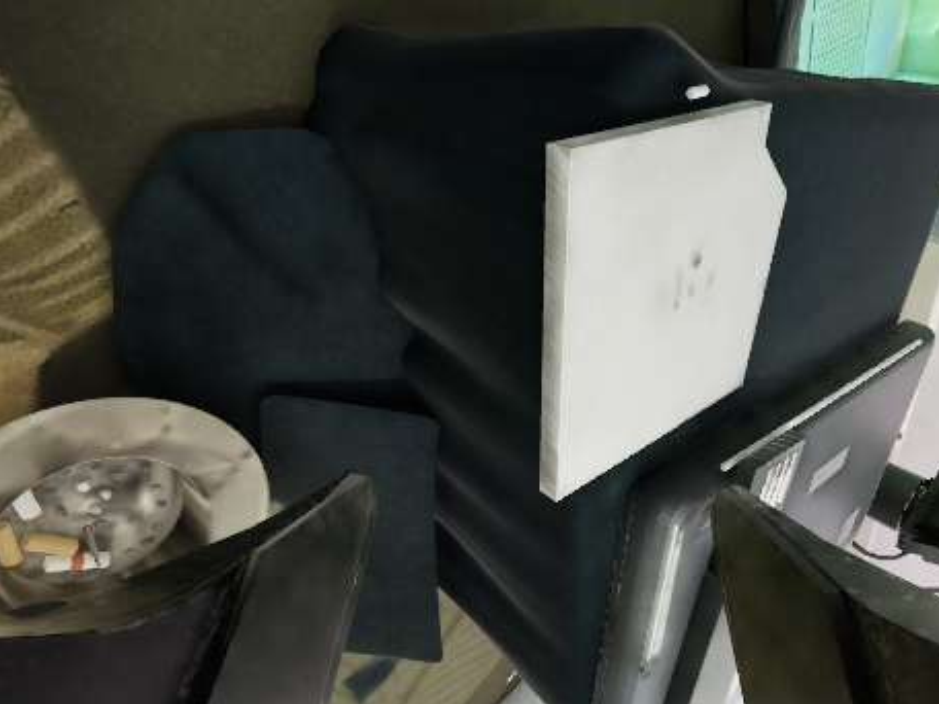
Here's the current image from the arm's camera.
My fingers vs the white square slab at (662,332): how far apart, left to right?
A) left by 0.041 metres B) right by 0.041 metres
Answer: B) right by 0.041 metres
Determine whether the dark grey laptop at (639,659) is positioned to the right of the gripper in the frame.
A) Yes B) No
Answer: A) Yes
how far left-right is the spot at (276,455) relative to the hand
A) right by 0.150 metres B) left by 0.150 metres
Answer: B) left by 0.150 metres
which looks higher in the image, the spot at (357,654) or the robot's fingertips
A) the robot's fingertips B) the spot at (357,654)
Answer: A) the robot's fingertips
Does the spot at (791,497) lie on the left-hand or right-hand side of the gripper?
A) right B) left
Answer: A) right
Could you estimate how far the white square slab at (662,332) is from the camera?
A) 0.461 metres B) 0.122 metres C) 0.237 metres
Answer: C) 0.237 metres
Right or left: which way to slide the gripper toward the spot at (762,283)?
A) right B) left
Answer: A) right
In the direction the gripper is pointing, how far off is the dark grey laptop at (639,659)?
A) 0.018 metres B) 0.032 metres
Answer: B) 0.032 metres
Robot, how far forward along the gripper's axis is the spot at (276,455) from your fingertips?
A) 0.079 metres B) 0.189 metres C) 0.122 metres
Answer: C) 0.122 metres
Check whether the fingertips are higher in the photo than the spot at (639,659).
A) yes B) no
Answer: A) yes
